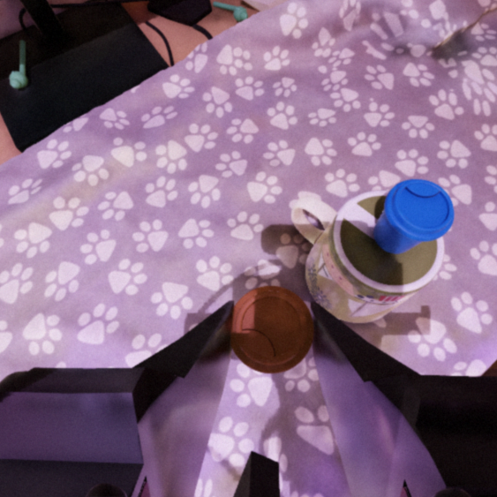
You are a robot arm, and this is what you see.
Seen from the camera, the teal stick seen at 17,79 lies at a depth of 0.384 meters.
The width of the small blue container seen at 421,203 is 0.047 meters.
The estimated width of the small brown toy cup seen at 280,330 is 0.031 meters.
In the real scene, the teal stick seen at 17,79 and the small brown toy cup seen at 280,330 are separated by 0.446 meters, point to point.
